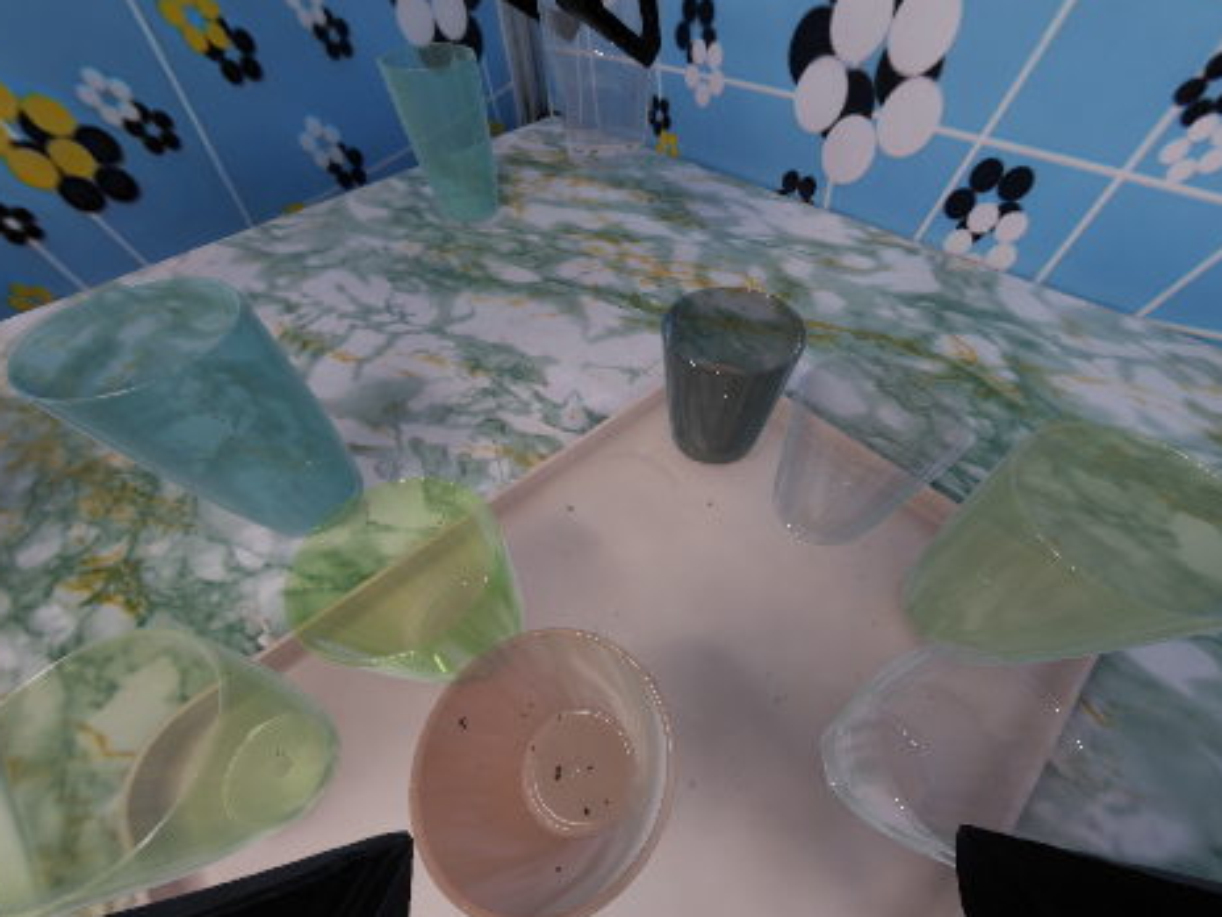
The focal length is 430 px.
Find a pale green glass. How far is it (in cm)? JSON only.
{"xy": [151, 749], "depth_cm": 16.4}
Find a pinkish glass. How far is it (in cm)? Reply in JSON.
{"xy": [549, 810], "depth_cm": 17.7}
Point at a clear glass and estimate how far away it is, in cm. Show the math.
Location: (854, 472)
Opposite edges: (797, 387), (908, 499)
Apparent size = sqrt((908 - 797)^2 + (499 - 387)^2) = 158 px
Physical size: about 7.0 cm
Depth = focal length * physical size / apparent size = 430 * 7.0 / 158 = 19.1 cm
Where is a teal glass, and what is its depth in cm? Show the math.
Location: (190, 404)
Opposite edges: (157, 474), (252, 308)
Apparent size = sqrt((252 - 157)^2 + (474 - 308)^2) = 191 px
Physical size: about 8.1 cm
Depth = focal length * physical size / apparent size = 430 * 8.1 / 191 = 18.2 cm
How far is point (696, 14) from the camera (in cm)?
46.5
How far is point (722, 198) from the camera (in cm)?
47.2
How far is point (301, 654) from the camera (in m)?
0.21
